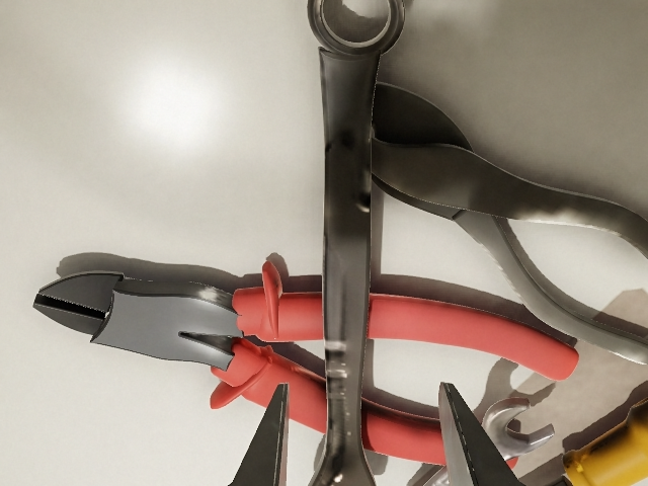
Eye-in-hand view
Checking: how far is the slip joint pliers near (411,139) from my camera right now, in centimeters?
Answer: Approximately 16.9 centimeters.
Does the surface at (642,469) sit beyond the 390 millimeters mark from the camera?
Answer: No.
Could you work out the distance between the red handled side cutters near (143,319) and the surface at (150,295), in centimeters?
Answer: Approximately 0.8 centimeters.
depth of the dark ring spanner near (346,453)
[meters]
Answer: Approximately 0.198 meters.
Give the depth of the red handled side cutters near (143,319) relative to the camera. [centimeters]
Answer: Approximately 18.4 centimeters.
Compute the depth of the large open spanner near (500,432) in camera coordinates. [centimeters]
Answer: Approximately 19.7 centimeters.
